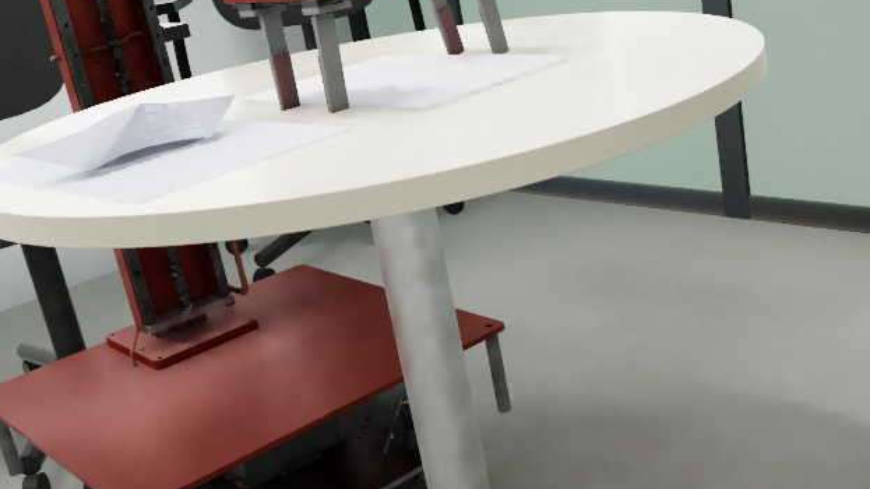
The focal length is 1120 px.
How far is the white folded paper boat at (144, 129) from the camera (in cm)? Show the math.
Actual span ≈ 17.4 cm
Edges: (39, 160), (230, 105)
Apparent span = √((230 - 39)² + (160 - 105)²) = 199 px
Distance from the camera = focal length × actual span / apparent span = 1120 × 17.4 / 199 = 97.9 cm
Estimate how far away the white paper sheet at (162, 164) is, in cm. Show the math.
Actual span ≈ 25.1 cm
Edges: (43, 188), (348, 127)
Apparent span = √((348 - 43)² + (188 - 127)²) = 311 px
Distance from the camera = focal length × actual span / apparent span = 1120 × 25.1 / 311 = 90.4 cm
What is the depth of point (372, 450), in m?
1.582
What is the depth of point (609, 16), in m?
1.386
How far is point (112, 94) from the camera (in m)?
1.598
